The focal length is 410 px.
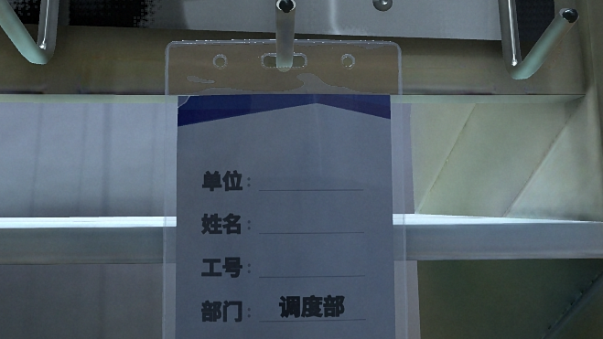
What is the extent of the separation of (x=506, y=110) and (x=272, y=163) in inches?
5.42

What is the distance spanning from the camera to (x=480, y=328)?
230 millimetres

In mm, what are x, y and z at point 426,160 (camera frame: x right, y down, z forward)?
(93, -7, 309)

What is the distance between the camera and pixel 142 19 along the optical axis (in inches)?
5.54

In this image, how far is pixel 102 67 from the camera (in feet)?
0.472

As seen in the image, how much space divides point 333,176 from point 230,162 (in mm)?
32

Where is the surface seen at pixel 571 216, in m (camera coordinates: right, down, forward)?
(0.103, 0.018, 0.161)

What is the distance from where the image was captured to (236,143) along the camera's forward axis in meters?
0.125

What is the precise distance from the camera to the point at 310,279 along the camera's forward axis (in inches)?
4.83

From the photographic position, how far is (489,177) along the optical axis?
22.0cm

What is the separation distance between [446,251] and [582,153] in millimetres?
67

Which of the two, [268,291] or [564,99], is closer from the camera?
[268,291]

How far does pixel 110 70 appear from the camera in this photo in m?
0.144

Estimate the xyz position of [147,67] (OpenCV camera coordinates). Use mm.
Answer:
(-55, -37, 145)

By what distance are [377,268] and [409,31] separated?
8.3 centimetres

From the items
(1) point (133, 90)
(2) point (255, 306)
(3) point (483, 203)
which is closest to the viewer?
(2) point (255, 306)

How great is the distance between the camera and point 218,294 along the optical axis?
0.121 m

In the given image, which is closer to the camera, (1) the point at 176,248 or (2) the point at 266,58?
(1) the point at 176,248

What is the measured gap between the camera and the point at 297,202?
4.88 inches

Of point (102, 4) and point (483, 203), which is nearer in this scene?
point (102, 4)

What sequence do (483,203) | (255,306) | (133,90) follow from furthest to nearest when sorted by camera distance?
(483,203), (133,90), (255,306)

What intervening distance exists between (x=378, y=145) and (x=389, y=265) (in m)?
0.037

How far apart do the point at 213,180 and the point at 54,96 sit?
0.234 feet
